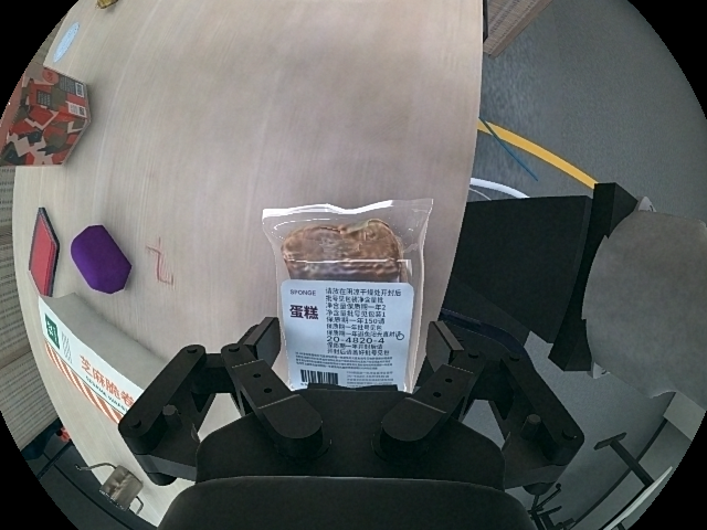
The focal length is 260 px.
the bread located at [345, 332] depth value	131 mm.
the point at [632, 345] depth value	110 mm.
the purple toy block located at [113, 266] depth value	158 mm.
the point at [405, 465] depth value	49 mm.
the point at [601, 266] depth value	144 mm.
